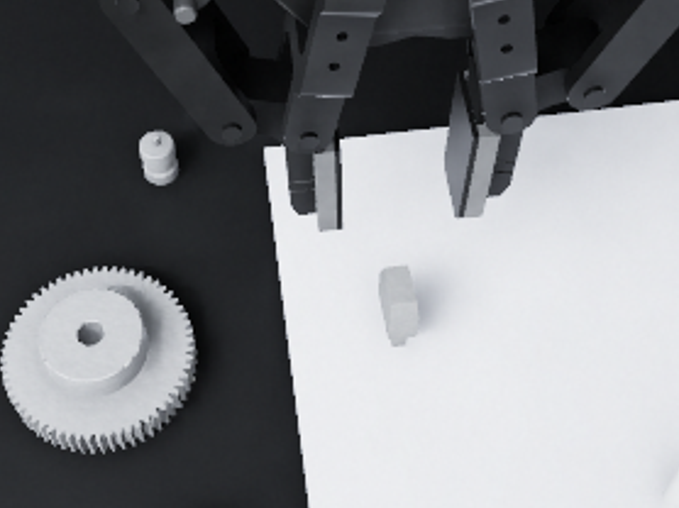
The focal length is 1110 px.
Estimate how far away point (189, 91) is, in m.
0.25
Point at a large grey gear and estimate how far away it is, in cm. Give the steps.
Position in the image: (142, 357)
Endpoints: (5, 383), (192, 337)
Apparent size = sqrt((192 - 5)^2 + (383 - 337)^2) = 193 px
True size: about 6.1 cm
Distance = focal length * true size / apparent size = 1110 * 6.1 / 193 = 35.1 cm
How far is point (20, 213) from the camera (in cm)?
39.8
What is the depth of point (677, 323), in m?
0.34
